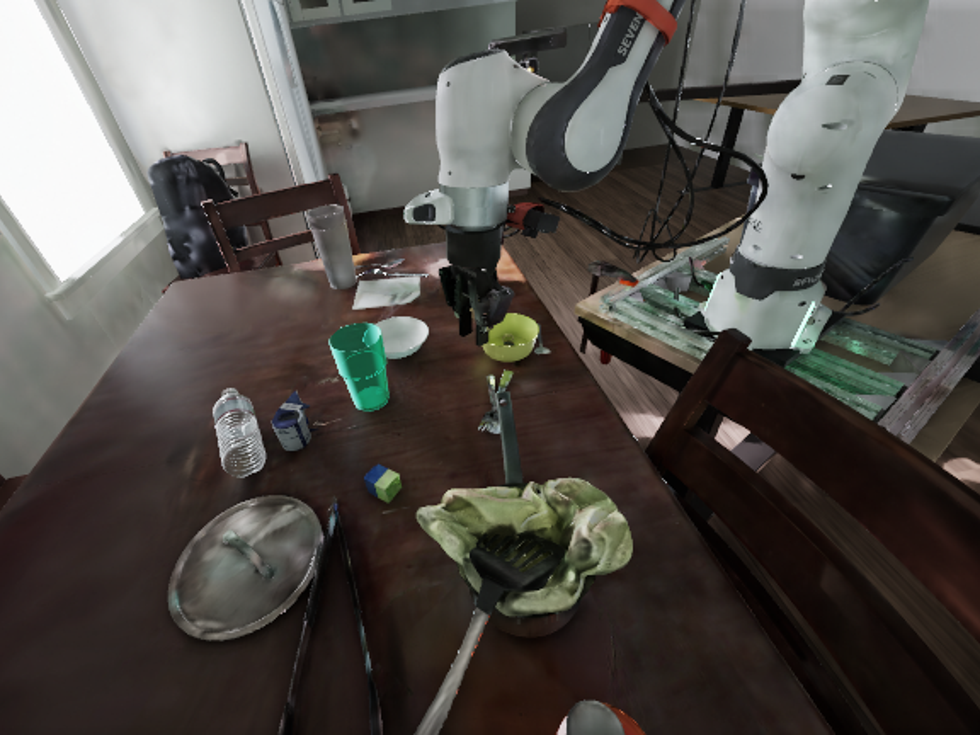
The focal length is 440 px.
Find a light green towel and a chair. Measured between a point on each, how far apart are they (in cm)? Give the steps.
Light green towel: at (468, 509), depth ≈ 49.3 cm
Chair: at (968, 550), depth ≈ 35.3 cm
Gap in the image plane ≈ 39.6 cm
Depth gap = 49.3 - 35.3 = 14.0 cm
Straight-line distance = √(gap in the image plane² + depth gap²) = √(39.6² + 14.0²) = 42.0 cm
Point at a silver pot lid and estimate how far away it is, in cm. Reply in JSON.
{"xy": [216, 599], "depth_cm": 53.1}
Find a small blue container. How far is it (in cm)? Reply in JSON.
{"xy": [286, 426], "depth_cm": 69.3}
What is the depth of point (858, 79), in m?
0.482
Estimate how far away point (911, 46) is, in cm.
51.2
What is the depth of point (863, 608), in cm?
41.6
